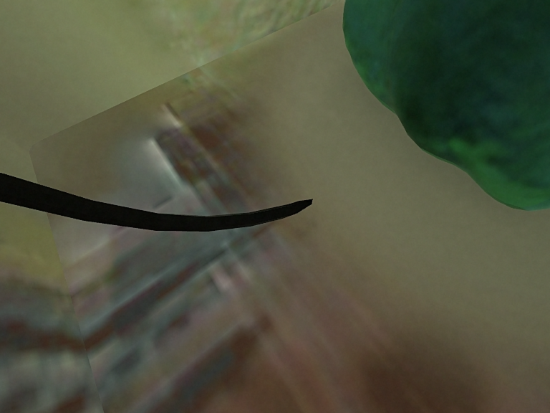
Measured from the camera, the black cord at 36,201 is 0.056 m away.
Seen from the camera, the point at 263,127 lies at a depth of 0.147 m.
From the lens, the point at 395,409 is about 0.082 m away.
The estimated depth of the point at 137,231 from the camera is 0.118 m.
